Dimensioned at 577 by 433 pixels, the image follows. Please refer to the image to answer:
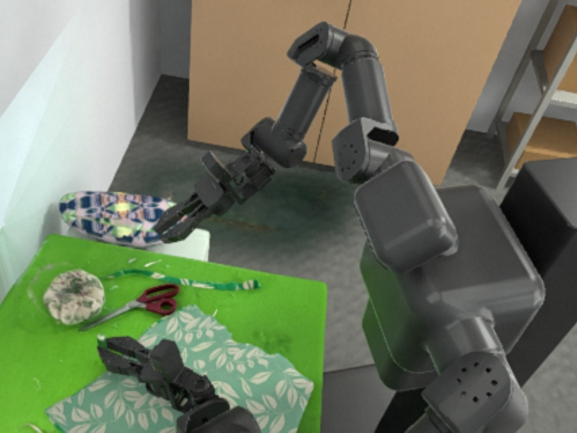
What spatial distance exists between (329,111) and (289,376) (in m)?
1.58

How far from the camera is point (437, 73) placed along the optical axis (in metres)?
2.51

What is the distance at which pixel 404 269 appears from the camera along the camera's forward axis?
90.5 centimetres

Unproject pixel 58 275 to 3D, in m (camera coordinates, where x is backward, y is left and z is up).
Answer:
(-1.378, 0.511, -0.131)

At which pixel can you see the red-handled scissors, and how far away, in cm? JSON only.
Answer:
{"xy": [142, 302], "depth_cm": 140.7}

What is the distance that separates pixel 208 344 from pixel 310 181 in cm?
160.6

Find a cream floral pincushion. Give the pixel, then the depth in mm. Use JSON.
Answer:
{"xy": [87, 298], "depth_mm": 1343}

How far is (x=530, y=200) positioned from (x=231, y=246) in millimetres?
1674

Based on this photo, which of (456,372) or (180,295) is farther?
(180,295)

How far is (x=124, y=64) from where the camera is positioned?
2.58 m

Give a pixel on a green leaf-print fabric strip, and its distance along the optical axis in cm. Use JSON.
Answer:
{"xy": [227, 287], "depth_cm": 148.1}

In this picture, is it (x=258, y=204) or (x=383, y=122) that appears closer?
(x=383, y=122)

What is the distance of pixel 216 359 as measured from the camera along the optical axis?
134.4 cm

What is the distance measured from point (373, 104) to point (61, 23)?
1.12 metres

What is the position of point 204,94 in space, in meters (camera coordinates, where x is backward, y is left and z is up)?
(-2.704, 0.364, 0.530)

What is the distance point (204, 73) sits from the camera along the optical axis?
2630 mm

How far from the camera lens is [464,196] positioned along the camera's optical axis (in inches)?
41.21

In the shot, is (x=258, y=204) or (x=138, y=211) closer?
(x=138, y=211)

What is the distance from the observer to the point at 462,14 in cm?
232.4

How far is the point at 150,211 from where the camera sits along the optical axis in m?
1.96
